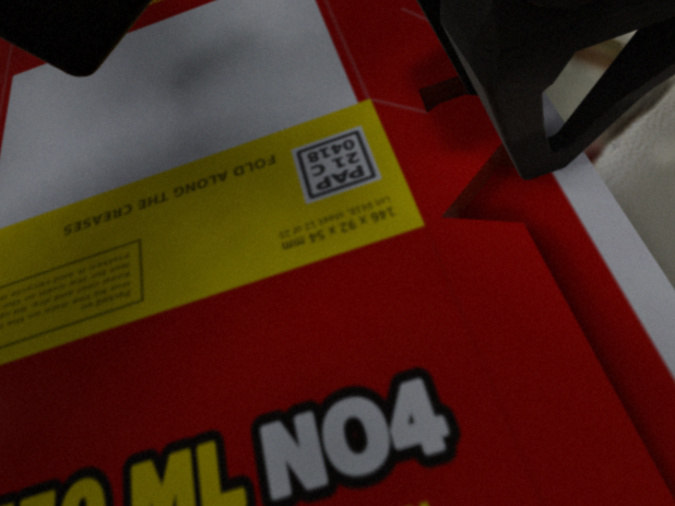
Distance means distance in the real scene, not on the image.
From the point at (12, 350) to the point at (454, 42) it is 15.4 cm.
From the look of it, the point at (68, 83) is 20.7 cm from the camera.
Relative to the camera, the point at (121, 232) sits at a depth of 16.1 cm.
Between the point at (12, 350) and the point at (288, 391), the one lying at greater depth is the point at (12, 350).
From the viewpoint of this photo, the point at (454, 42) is 8.9 cm away.
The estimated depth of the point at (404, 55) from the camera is 17.3 cm.
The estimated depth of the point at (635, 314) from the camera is 12.8 cm.
